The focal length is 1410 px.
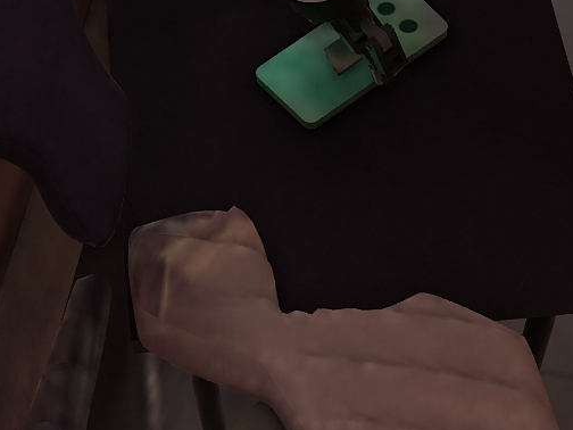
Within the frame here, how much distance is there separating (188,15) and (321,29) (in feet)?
0.430

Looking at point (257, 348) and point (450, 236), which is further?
point (450, 236)

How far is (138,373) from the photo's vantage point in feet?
5.461

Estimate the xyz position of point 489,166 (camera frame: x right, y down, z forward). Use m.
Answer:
(0.179, -0.043, 1.257)

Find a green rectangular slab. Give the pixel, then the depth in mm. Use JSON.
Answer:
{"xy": [310, 84], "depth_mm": 1291}

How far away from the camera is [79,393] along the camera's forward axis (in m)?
1.295

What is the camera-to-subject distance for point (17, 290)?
4.090ft

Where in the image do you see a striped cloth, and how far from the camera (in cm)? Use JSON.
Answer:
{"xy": [374, 410], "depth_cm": 109.7}

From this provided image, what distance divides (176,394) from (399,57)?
23.36 inches

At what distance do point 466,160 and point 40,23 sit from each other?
46.0cm

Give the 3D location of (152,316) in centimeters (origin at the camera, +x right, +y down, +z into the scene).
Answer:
(-10.9, 8.3, 115.7)

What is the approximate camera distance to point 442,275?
120.3 centimetres

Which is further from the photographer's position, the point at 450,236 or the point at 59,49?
the point at 450,236

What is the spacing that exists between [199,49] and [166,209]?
177 millimetres

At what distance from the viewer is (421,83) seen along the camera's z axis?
1304 mm

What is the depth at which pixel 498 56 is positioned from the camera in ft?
4.320

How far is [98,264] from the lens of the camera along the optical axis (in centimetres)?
173.9

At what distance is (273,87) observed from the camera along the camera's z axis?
1.290 metres
